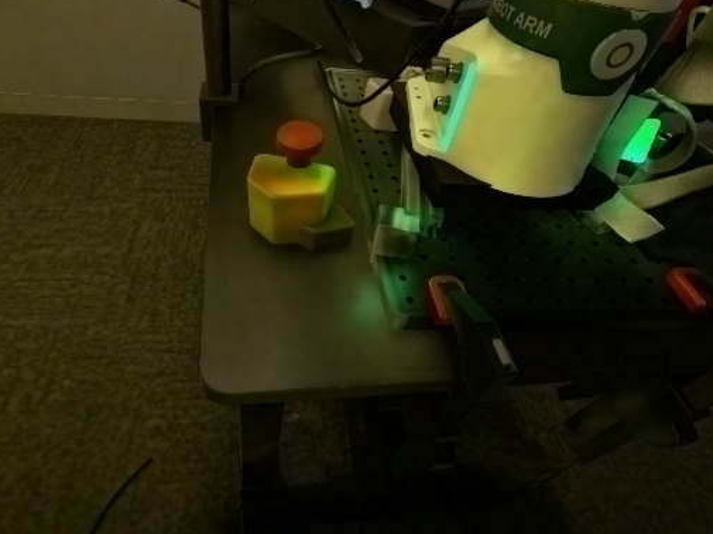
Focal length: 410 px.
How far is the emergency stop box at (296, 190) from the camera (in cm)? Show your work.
Real size ~ 8.0 cm
Opposite edges: (250, 207), (335, 177)
Size in pixels = sqrt((335 - 250)**2 + (207 - 177)**2) = 90 px
Distance from the camera = focal length * real size / size in pixels = 410 * 8.0 / 90 = 36.4 cm
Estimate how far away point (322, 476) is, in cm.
101.2
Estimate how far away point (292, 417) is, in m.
1.106
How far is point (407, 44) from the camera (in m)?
0.582
